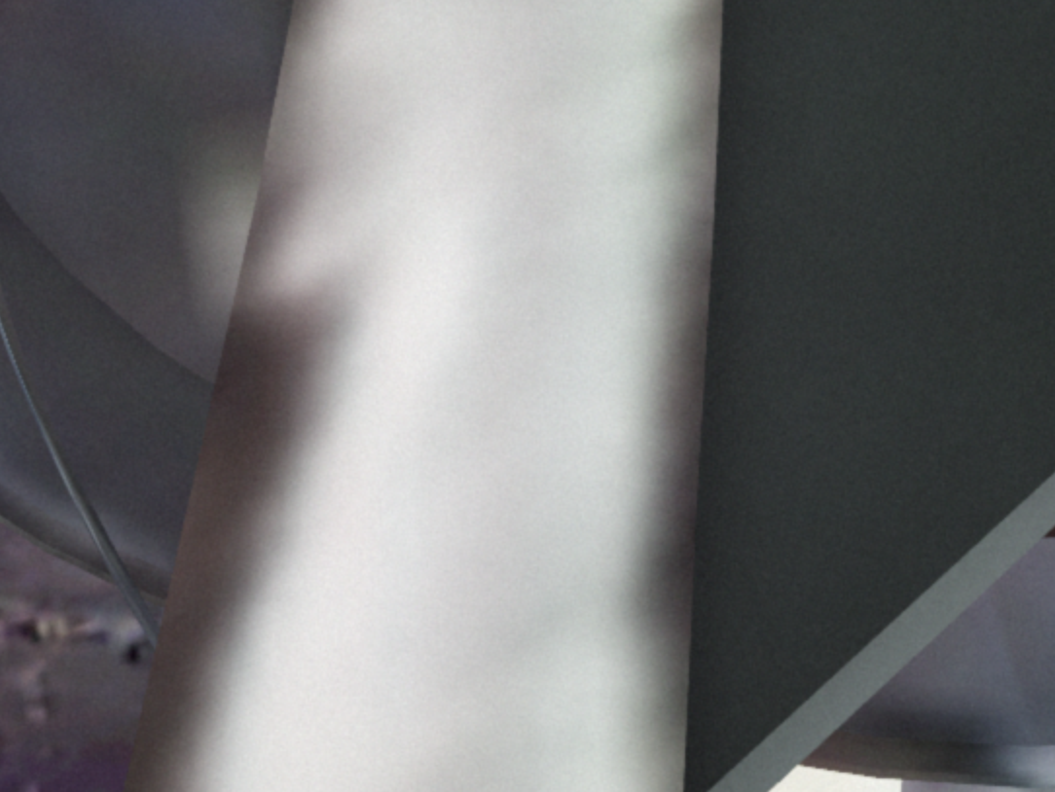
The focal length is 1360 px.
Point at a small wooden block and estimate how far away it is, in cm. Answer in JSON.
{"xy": [524, 551], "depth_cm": 11.8}
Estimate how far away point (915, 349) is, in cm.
13.8
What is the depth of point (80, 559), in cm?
19.3
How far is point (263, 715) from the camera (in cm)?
11.5
